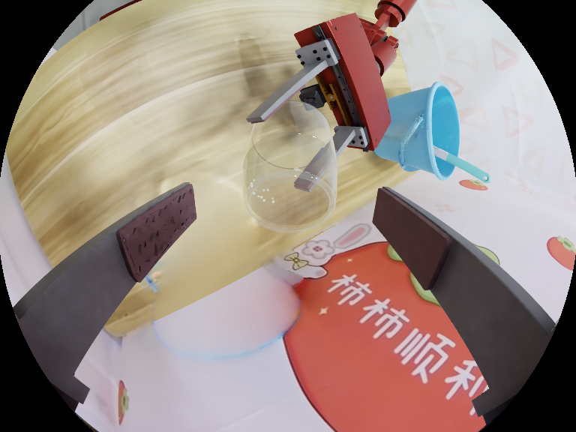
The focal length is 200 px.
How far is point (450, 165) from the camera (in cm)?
34.1
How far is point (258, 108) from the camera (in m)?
0.14
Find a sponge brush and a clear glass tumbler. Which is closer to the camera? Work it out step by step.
Sponge brush: pixel (443, 153), depth ≈ 33.4 cm
Clear glass tumbler: pixel (294, 142), depth ≈ 11.0 cm
Compare the depths: 11.0 < 33.4
Closer to the camera: clear glass tumbler
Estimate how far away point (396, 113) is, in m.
0.31
